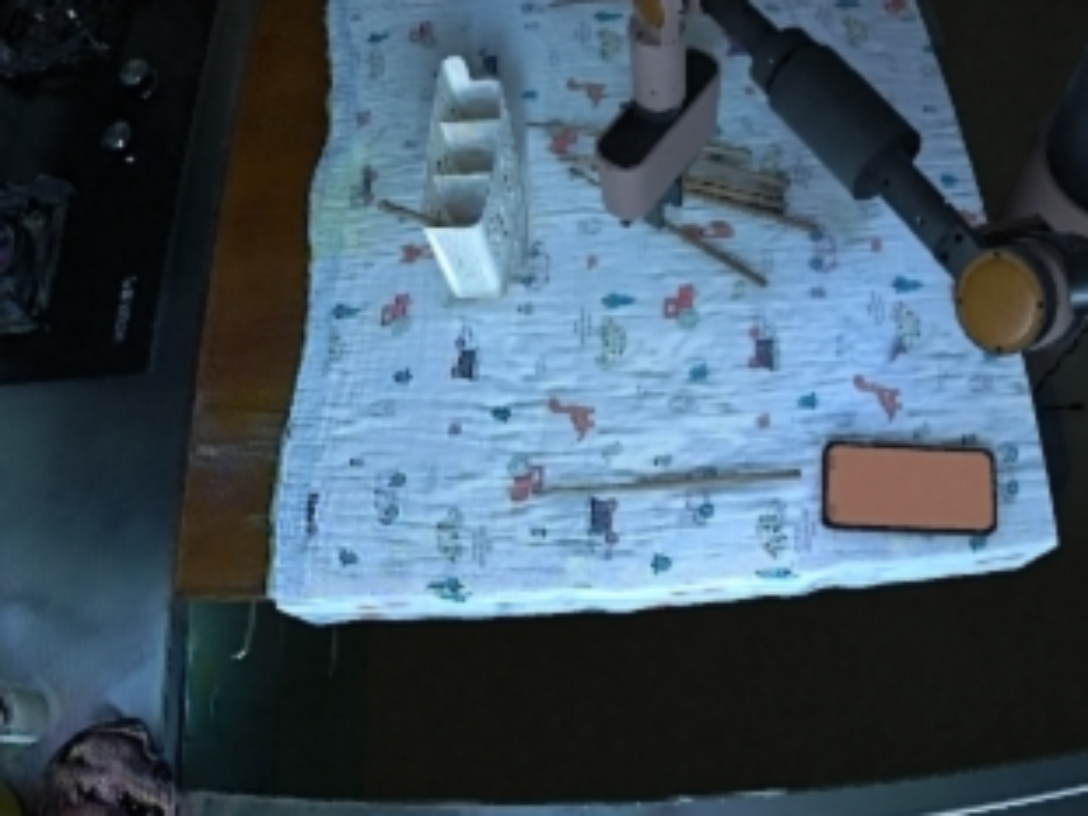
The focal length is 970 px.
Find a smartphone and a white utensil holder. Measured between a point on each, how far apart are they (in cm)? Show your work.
Smartphone: pixel (879, 495), depth ~ 78.3 cm
White utensil holder: pixel (477, 194), depth ~ 89.3 cm
Gap across the image ~ 44.3 cm
Depth gap = 89.3 - 78.3 = 11.0 cm
Straight-line distance = sqrt(gap across the image**2 + depth gap**2) = sqrt(44.3**2 + 11.0**2) = 45.6 cm
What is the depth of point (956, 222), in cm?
51.1
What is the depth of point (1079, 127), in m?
0.790
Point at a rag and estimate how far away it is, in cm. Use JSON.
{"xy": [103, 789], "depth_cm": 81.2}
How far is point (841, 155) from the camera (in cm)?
55.1
